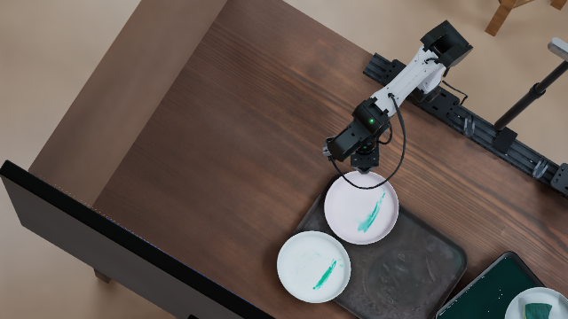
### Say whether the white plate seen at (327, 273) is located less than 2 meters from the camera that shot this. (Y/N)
N

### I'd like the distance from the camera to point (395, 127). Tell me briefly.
It's 4.64 meters away.

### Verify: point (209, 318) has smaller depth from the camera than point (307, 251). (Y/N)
Y

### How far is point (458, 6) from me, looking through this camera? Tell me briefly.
5.52 meters, roughly.

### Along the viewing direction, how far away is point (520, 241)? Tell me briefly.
Maybe 4.59 meters.

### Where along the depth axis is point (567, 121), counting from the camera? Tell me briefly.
About 5.46 meters from the camera.

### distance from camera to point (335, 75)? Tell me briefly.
It's 4.66 meters away.

